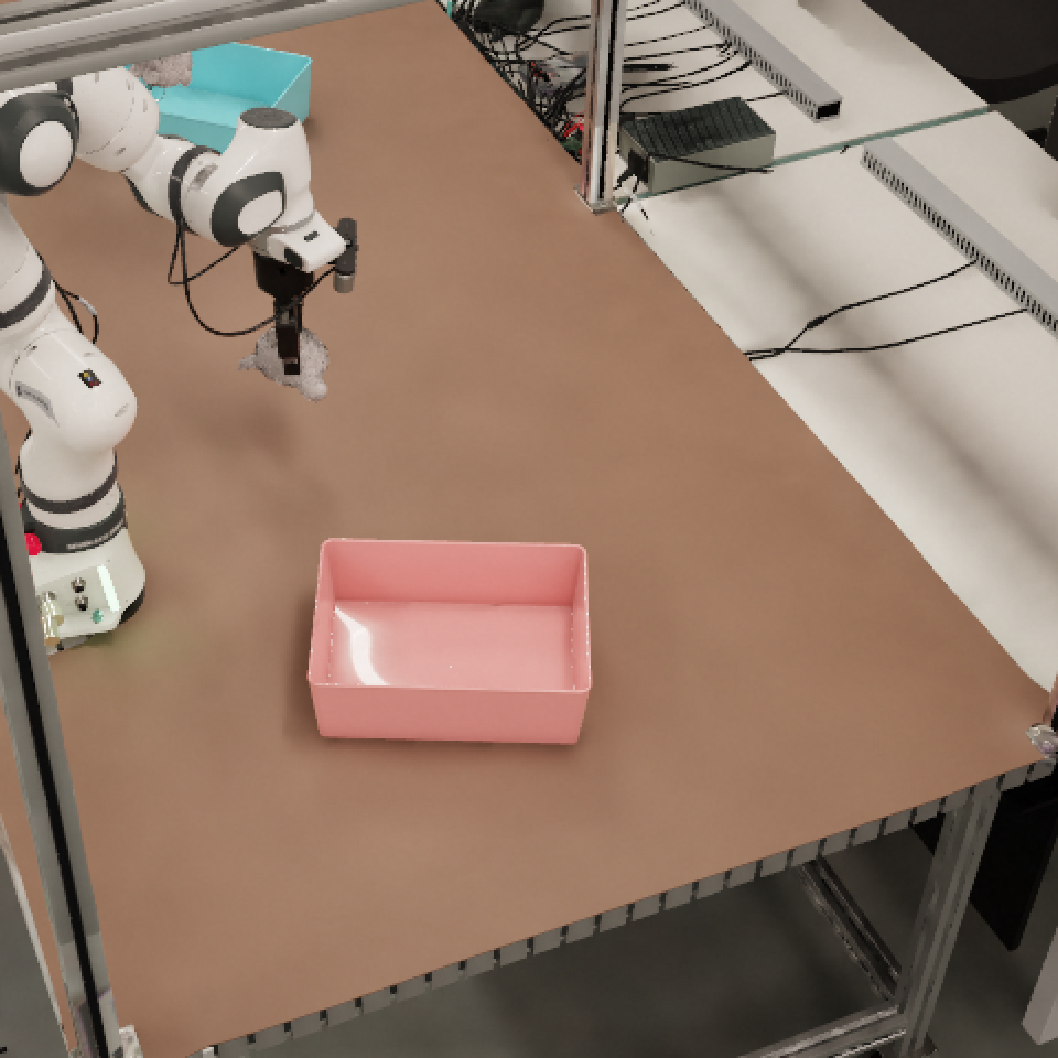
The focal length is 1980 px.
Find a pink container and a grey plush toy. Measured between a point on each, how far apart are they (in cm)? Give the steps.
Pink container: at (514, 644), depth ≈ 242.7 cm
Grey plush toy: at (270, 360), depth ≈ 257.7 cm
Offset across the image ≈ 47.4 cm
Depth offset = 257.7 − 242.7 = 15.0 cm
Distance = √(offset across the image² + depth offset²) = √(47.4² + 15.0²) = 49.7 cm
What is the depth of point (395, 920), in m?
2.14
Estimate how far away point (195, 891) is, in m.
2.17
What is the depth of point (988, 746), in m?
2.30
